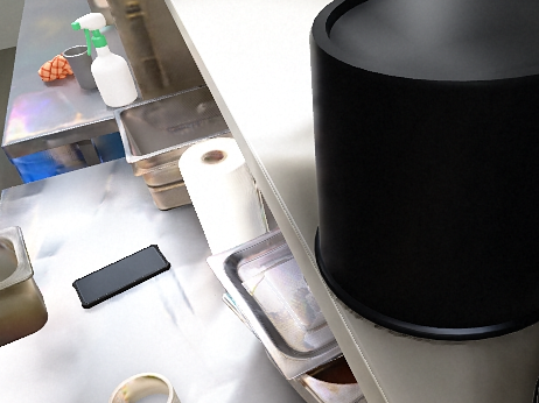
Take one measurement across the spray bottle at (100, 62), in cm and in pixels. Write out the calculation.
Actual size ~ 7.3 cm
Endpoints: (91, 66), (117, 55)
Size in pixels = sqrt((117 - 91)**2 + (66 - 55)**2) = 28 px
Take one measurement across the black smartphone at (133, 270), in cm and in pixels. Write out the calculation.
Actual size ~ 16.6 cm
Endpoints: (78, 296), (164, 256)
Size in pixels = sqrt((164 - 78)**2 + (296 - 256)**2) = 95 px
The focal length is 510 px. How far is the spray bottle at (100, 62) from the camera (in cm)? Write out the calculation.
Distance from the camera = focal length * actual size / size in pixels = 510 * 7.3 / 28 = 133.0 cm
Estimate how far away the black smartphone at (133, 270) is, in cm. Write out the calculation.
Distance from the camera = focal length * actual size / size in pixels = 510 * 16.6 / 95 = 89.1 cm
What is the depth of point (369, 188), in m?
0.15
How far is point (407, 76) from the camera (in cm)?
12.1
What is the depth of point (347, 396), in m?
0.61
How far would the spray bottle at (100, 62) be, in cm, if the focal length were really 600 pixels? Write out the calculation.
Distance from the camera = focal length * actual size / size in pixels = 600 * 7.3 / 28 = 156.4 cm
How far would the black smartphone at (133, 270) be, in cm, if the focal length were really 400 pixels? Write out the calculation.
Distance from the camera = focal length * actual size / size in pixels = 400 * 16.6 / 95 = 69.9 cm
